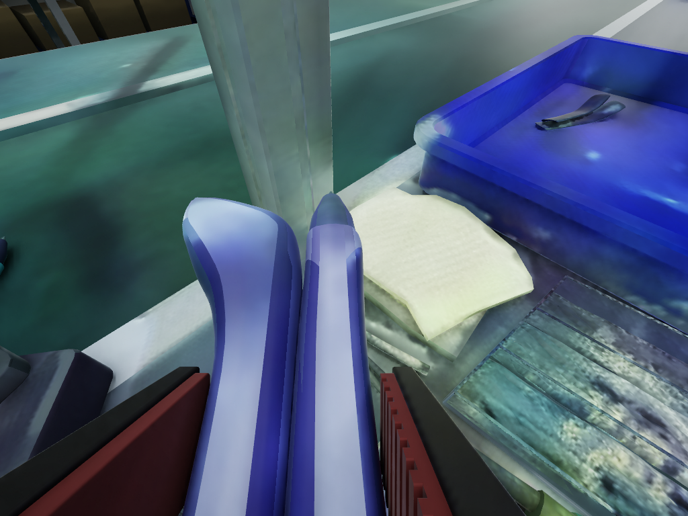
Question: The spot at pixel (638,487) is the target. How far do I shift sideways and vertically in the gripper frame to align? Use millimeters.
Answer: right by 148 mm, down by 71 mm

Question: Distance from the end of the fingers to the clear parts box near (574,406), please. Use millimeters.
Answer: approximately 166 mm

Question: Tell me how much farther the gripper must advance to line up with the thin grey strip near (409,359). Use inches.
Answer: approximately 4.4 in

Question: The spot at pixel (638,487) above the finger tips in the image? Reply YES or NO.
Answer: NO

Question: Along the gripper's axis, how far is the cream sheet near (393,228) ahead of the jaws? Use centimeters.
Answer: approximately 16.9 cm

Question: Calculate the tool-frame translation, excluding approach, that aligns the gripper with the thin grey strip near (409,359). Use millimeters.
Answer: right by 51 mm, down by 28 mm

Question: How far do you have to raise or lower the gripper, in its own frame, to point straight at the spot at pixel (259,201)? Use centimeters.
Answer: up by 7.3 cm

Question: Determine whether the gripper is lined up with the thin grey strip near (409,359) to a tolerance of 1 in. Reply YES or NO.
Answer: NO

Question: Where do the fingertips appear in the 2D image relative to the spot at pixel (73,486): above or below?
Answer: above

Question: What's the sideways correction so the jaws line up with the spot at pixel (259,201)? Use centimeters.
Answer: left by 4.7 cm

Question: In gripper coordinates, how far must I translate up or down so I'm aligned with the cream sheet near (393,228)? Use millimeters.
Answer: up by 57 mm

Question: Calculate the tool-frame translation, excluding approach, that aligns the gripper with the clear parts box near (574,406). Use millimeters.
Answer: right by 133 mm, down by 44 mm

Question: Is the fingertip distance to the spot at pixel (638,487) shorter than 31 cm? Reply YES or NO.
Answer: YES

